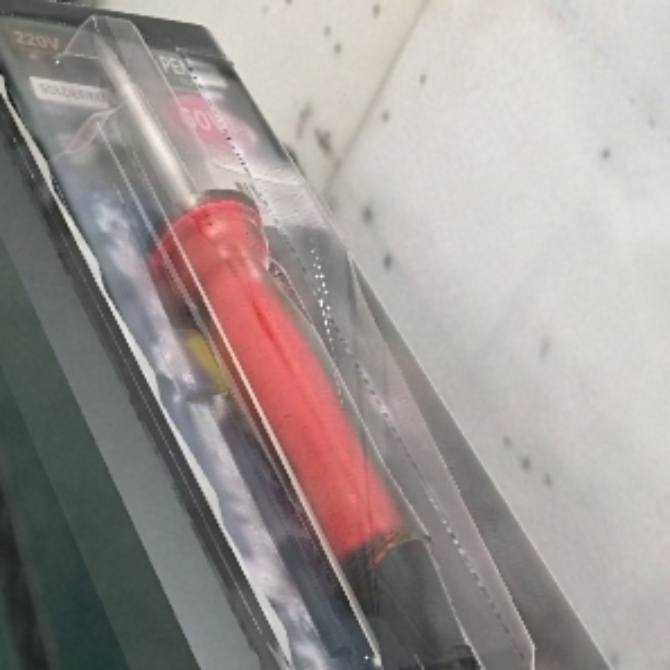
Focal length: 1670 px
Between the surface at 179,39 and the surface at 98,298, what's closest to the camera?
=> surface at 98,298
Which is the more faraway one, the surface at 201,32 or the surface at 134,371?
=> surface at 201,32
I need to know if the surface at 219,152 is closer than 97 cm to the camera. Return a boolean.
=> true
What's farther from the viewpoint: the surface at 53,152 or the surface at 179,30?
=> surface at 179,30
Roughly how far is the surface at 134,371 from the surface at 53,152 in the actual scene? (Unit: cm) Roughly is fine. Just the number.
=> 42
Give me the direct distance from the surface at 201,32 to the surface at 98,298. (Unit: cm) Roughly is fine. Just the number.
=> 52
Can you measure the surface at 219,152 to the surface at 179,30? (Unit: cm) Roughly is fine. Just the number.
=> 7
